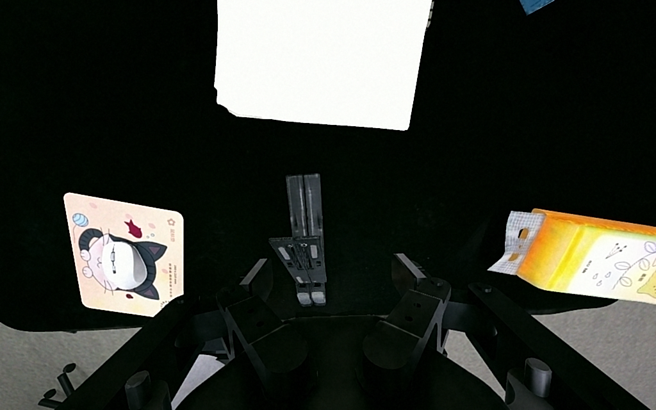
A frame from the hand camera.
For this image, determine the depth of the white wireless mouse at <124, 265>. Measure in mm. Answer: About 380mm.
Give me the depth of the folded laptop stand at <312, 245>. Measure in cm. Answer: Approximately 24.9cm.
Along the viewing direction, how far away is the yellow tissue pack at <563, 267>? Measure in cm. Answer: Maybe 33.5cm.
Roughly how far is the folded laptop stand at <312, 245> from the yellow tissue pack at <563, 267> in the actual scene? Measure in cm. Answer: They're about 42.0cm apart.
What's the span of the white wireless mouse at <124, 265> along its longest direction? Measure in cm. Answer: around 9.9cm
